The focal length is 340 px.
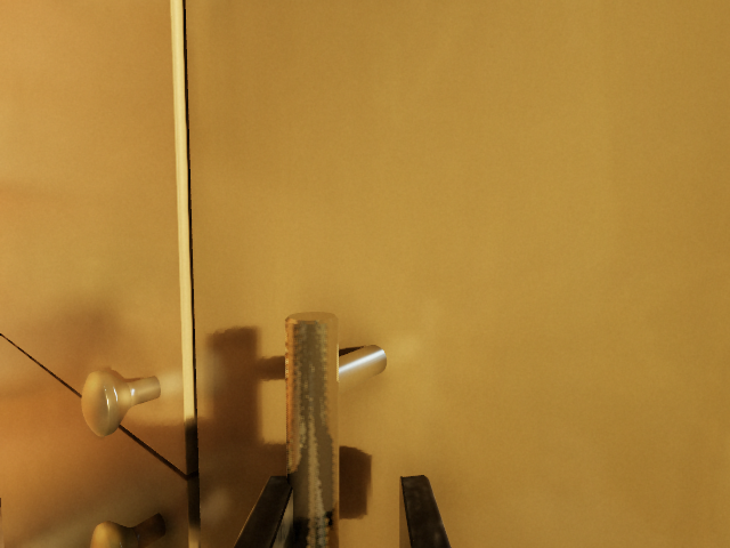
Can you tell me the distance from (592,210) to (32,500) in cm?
58.5

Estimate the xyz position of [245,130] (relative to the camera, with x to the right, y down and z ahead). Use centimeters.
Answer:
(-4.4, -5.2, 12.4)

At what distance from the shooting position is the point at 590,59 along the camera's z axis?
6.2 centimetres

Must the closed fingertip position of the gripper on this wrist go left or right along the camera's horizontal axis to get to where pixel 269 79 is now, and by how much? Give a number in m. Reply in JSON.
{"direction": "left", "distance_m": 0.028}

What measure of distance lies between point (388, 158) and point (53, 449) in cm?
41.5

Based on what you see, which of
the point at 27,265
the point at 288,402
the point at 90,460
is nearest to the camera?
the point at 288,402

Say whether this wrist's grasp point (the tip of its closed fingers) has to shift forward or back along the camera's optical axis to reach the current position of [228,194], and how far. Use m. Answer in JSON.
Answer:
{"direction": "forward", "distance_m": 0.053}

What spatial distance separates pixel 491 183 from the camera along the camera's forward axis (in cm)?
7.4

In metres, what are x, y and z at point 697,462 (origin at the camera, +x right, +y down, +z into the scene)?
(0.056, 0.032, 0.056)

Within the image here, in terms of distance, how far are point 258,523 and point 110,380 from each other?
0.133m

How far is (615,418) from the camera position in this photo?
0.206 ft

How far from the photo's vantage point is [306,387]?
6.9cm

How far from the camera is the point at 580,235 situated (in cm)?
6.5

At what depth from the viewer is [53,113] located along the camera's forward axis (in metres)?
0.258

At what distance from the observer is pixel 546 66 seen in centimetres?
6.7

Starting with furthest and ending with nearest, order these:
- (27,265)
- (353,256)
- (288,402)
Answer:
(27,265) → (353,256) → (288,402)

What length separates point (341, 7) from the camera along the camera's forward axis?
95 millimetres

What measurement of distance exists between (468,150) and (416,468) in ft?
0.264

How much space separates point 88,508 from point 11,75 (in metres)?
0.403

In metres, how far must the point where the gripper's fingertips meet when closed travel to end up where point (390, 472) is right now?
0.019

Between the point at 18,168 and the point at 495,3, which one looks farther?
the point at 18,168

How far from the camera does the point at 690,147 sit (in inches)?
2.17

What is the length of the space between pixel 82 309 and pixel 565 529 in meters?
0.298

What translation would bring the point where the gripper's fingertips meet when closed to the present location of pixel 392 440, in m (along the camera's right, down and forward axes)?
(0.012, -0.011, 0.014)

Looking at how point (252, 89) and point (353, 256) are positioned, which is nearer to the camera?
point (353, 256)

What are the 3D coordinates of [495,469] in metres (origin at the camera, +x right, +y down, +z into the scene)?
(0.030, 0.044, 0.076)

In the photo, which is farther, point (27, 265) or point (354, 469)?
point (27, 265)
